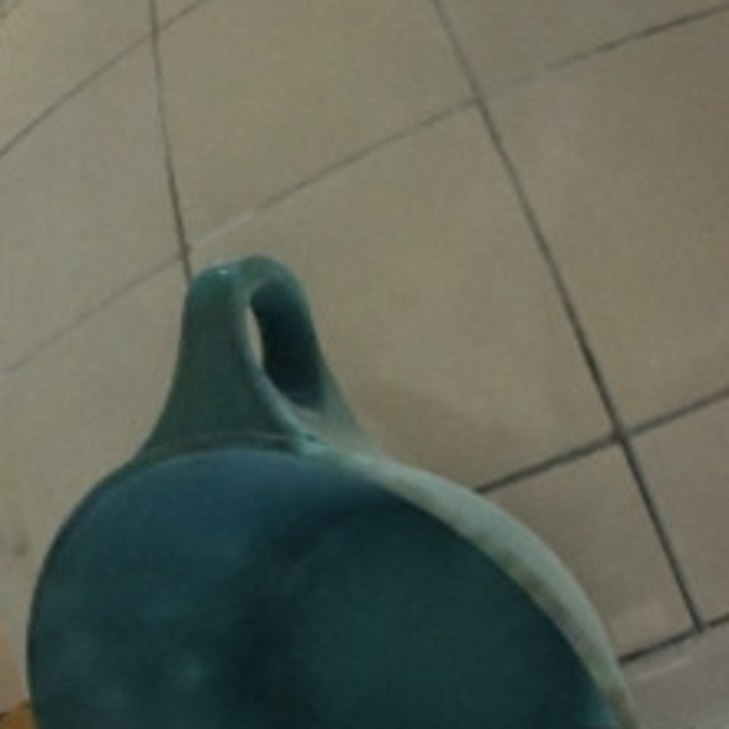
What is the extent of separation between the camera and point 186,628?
0.414 ft

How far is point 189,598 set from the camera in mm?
126

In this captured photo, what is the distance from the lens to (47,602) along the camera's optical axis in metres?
0.095

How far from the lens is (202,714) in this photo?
125 millimetres

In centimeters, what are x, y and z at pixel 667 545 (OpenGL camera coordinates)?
(7.7, -4.8, -15.3)

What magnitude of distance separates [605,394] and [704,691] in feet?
0.282

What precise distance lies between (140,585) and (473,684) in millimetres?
69

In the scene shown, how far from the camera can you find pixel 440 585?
5.08 inches

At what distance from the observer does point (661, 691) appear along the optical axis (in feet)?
0.480

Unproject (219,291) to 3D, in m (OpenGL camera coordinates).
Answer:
(-0.019, 0.009, -0.085)

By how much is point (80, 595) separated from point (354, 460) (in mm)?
62

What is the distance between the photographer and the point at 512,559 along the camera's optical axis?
66 millimetres

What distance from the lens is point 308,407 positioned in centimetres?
9.4

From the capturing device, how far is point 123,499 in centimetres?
9.4

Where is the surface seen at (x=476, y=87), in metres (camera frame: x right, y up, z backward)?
(0.032, 0.087, -0.194)
